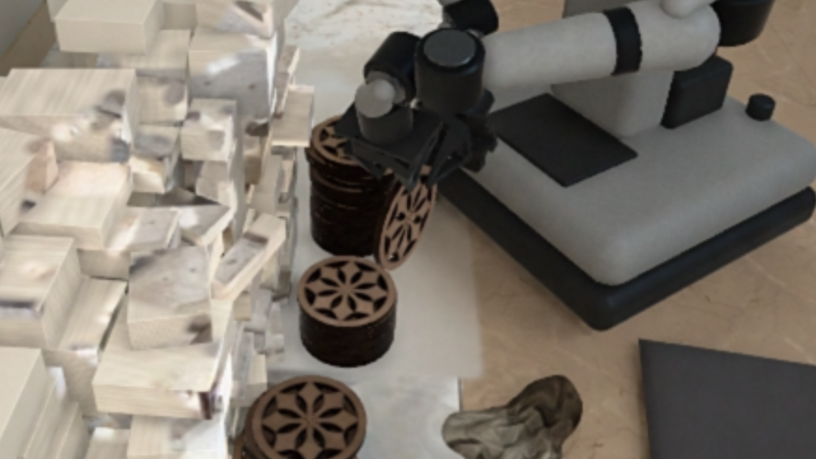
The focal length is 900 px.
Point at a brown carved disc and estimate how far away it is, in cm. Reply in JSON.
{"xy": [342, 314], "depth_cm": 119.4}
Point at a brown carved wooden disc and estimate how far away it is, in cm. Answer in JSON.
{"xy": [398, 200], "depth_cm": 104.4}
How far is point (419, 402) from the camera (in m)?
1.184
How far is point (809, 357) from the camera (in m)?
1.267
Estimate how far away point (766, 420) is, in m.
1.136
